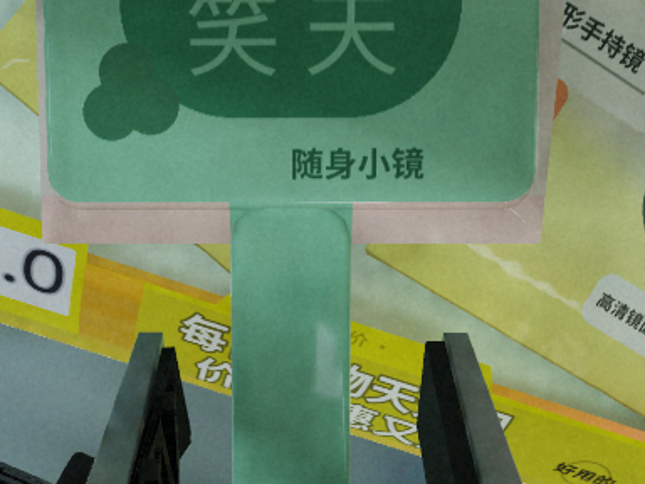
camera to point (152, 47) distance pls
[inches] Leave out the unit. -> 5.7
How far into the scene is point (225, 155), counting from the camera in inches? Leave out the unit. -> 5.8
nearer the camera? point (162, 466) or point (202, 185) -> point (162, 466)
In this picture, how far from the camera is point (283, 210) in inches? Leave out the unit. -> 5.8
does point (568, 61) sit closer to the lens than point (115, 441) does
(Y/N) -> N
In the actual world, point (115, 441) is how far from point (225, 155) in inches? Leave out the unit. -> 2.2
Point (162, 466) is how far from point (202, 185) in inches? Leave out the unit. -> 2.1
